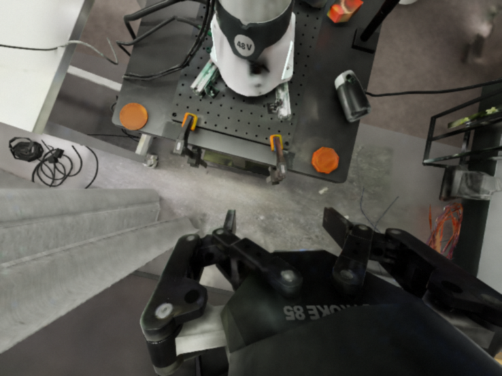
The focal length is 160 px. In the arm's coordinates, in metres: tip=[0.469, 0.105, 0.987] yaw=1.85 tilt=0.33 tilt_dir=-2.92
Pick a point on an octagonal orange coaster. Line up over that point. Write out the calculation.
Octagonal orange coaster: pixel (325, 160)
Spot straight below the gripper: (250, 196)
Offset right in the image ~ 0.166 m
Offset up in the image ~ 0.097 m
Image right, in the arm's axes = (cos(yaw), sin(yaw)) = (cos(1.85), sin(1.85)) = (-0.276, 0.961)
Image up, in the arm's axes = (-sin(yaw), cos(yaw)) = (-0.961, -0.276)
Move = offset right * image right + offset up * image up = 0.166 * (-0.276, 0.961) + 0.097 * (-0.961, -0.276) = (-0.139, 0.133) m
Goal = tip + move = (0.469, 0.105) + (-0.139, 0.133) = (0.330, 0.238) m
Distance to move = sqrt((-0.139)**2 + 0.133**2) = 0.192 m
Lined up before moving (within 0.02 m)? 0.192 >= 0.02, so no
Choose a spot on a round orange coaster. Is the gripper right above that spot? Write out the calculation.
Round orange coaster: pixel (139, 117)
Spot straight below the gripper: (250, 196)
Offset right in the image ~ -0.286 m
Offset up in the image ~ 0.215 m
Image right, in the arm's axes = (cos(yaw), sin(yaw)) = (cos(1.85), sin(1.85)) = (-0.276, 0.961)
Image up, in the arm's axes = (-sin(yaw), cos(yaw)) = (-0.961, -0.276)
Move = offset right * image right + offset up * image up = -0.286 * (-0.276, 0.961) + 0.215 * (-0.961, -0.276) = (-0.128, -0.334) m
Goal = tip + move = (0.469, 0.105) + (-0.128, -0.334) = (0.341, -0.229) m
Distance to move = sqrt((-0.128)**2 + (-0.334)**2) = 0.358 m
Lined up (within 0.02 m)? 0.358 >= 0.02, so no
